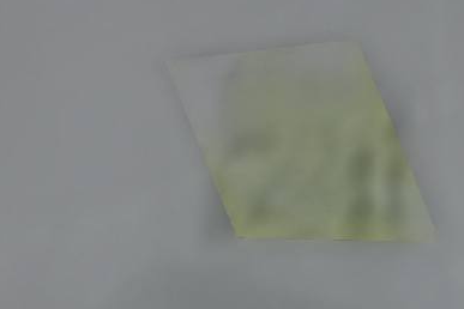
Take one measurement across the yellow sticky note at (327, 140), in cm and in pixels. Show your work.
Actual size ~ 7.2 cm
Edge pixels: (216, 186), (388, 115)
Size in pixels = sqrt((388 - 216)**2 + (186 - 115)**2) = 186 px
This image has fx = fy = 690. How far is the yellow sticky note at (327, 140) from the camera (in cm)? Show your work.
Distance = focal length * actual size / size in pixels = 690 * 7.2 / 186 = 26.7 cm
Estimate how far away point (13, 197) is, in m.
0.249
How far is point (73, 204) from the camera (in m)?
0.249
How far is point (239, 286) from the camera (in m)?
0.239
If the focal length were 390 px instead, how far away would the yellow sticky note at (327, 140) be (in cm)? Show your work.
Distance = focal length * actual size / size in pixels = 390 * 7.2 / 186 = 15.1 cm
